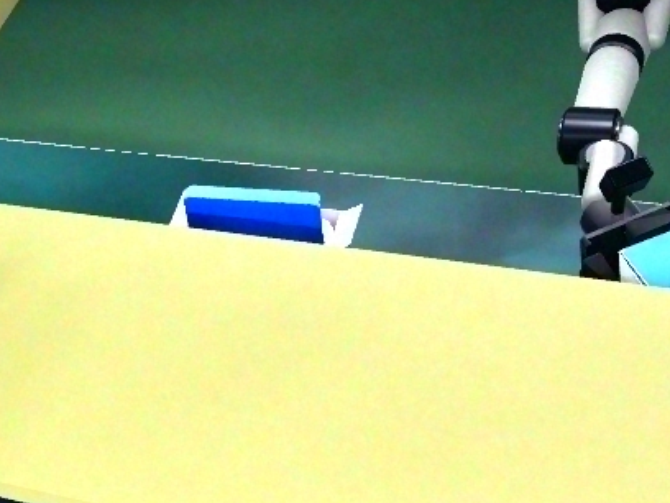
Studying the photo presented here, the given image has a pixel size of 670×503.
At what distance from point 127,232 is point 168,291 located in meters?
0.10

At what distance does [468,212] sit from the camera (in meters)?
1.92

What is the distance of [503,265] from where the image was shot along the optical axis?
184.4 centimetres

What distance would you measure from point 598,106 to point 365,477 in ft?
1.94

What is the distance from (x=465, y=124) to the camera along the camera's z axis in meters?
3.12

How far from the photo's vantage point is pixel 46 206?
2.06 m

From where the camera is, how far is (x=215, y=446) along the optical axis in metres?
1.24

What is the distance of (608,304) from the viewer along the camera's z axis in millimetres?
1279

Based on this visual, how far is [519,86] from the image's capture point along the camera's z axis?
3.17m

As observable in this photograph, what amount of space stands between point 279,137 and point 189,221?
4.707 ft

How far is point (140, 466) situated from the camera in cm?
123.9

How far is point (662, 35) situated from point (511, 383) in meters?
0.65

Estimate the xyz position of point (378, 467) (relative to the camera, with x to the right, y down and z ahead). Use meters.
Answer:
(0.037, 0.184, 1.200)

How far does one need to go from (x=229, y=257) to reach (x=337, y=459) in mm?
273

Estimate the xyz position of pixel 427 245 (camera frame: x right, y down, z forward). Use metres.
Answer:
(0.121, -0.007, 1.888)

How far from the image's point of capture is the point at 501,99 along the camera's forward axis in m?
3.16

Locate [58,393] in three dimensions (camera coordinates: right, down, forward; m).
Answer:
(-0.262, 0.135, 1.311)

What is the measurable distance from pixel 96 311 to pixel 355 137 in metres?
1.83
